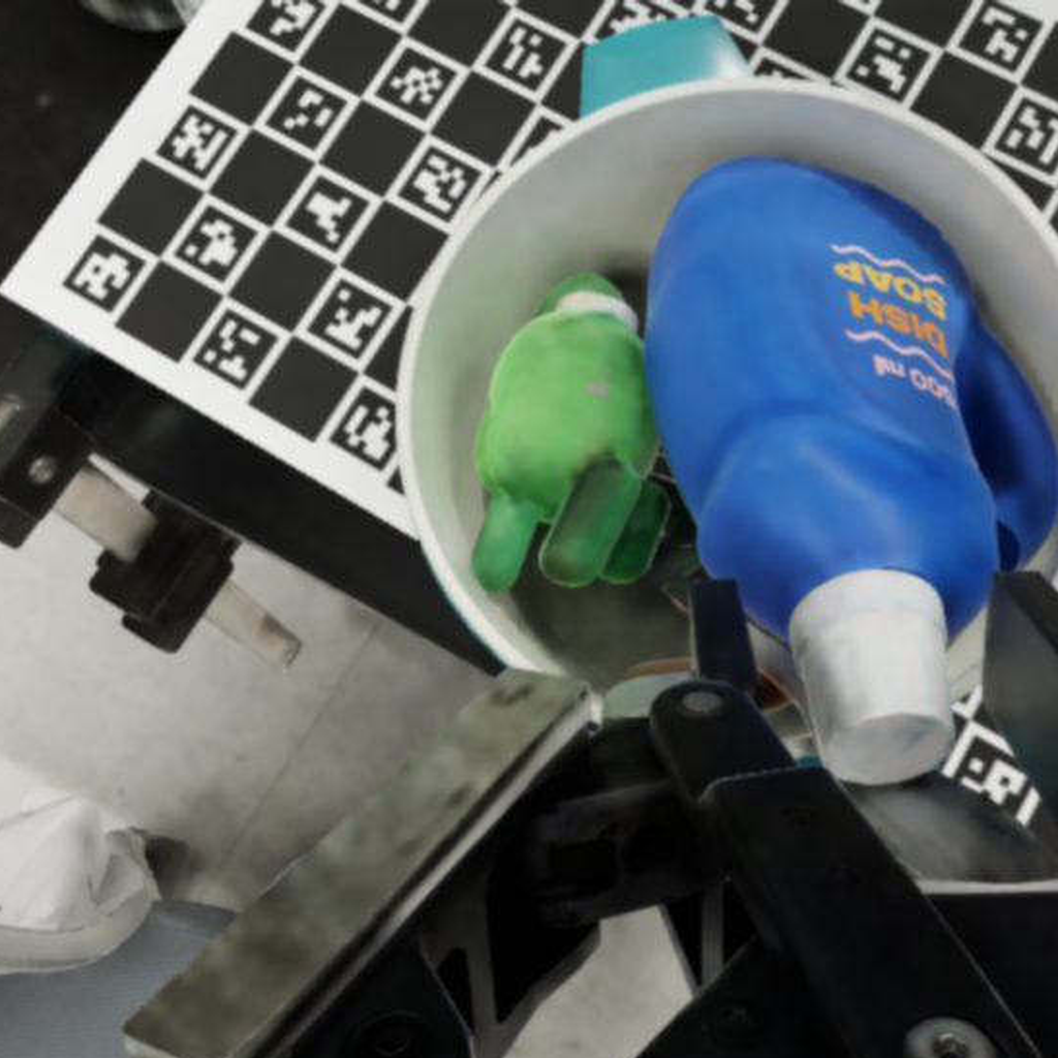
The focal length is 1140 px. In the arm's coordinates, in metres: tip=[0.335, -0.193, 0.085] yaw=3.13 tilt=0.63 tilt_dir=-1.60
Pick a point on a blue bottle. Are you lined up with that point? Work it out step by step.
Blue bottle: at (867, 328)
Where the gripper would land if lowered straight down: (851, 644)
Offset right in the image ≈ 0.006 m
Offset up in the image ≈ 0.055 m
Image right, in the arm's axes = (cos(yaw), sin(yaw)) = (cos(3.13), sin(3.13)) = (-1.000, 0.012)
Image up, in the arm's axes = (-sin(yaw), cos(yaw)) = (-0.012, -1.000)
Move = offset right × image right + offset up × image up = 0.006 × (-1.000, 0.012) + 0.055 × (-0.012, -1.000) = (-0.007, -0.055) m
Goal = tip + move = (0.335, -0.193) + (-0.007, -0.055) = (0.328, -0.248) m
Length of the move = √((-0.007)² + (-0.055)²) = 0.055 m
Lined up (within 0.02 m)? 0.055 ≥ 0.02, so no
